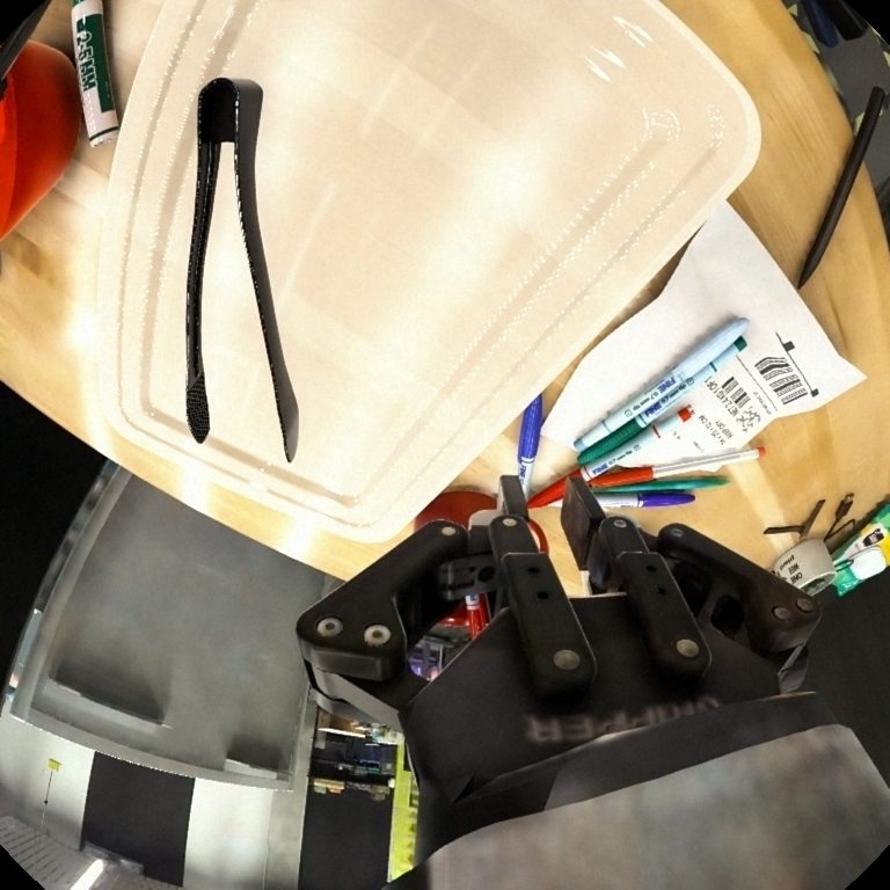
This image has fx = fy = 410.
(1) What's the left-right and up-down distance between where the gripper is pointing and the thin black rod @ (815, 252) in centimetres? No need to be exact. Leave out the unit. Use signs: + is right and down.
Solution: 17, -13
(2) Gripper needs to go left or right to reach the red capped pen @ (752, 452)?
Solution: right
(3) How far should you strafe to line up with the point at (825, 493) in centimetres? No need to be exact. Leave out the unit. Count right as positive.
Solution: 37
(4) In the approach direction, what's the distance between the fingertips and the thin black rod @ (815, 252) in centimetres? No need to be exact. Leave out the unit.
Solution: 4
